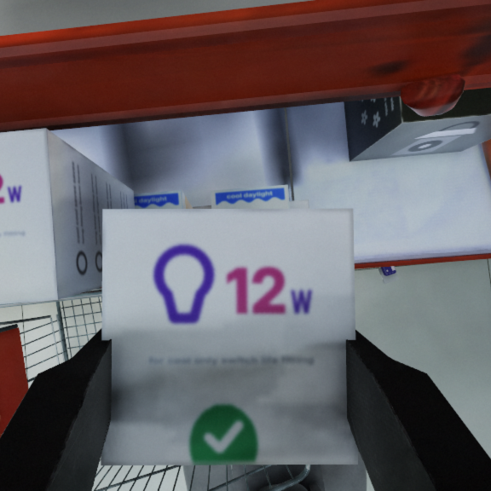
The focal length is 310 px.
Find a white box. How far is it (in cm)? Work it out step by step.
Position in the image: (264, 360)
Edge pixels: (228, 209), (229, 464)
Apparent span = √((229 − 228)² + (464 − 209)²) = 255 px
Actual span ≈ 6.5 cm
Distance = focal length × actual span ÷ apparent span = 310 × 6.5 ÷ 255 = 7.9 cm
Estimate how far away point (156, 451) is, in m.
0.08
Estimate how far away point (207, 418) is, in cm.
7.8
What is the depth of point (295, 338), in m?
0.08
